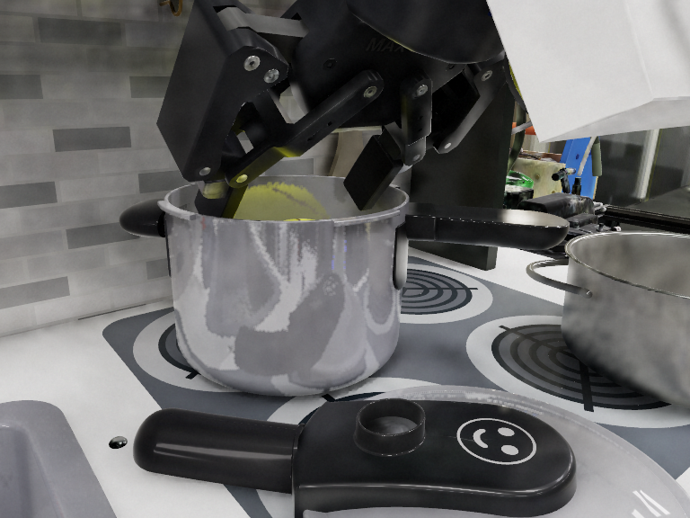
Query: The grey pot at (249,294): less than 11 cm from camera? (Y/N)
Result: N
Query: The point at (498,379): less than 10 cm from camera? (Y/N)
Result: N
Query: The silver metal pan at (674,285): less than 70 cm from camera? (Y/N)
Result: Y
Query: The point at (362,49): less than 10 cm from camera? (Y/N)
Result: N
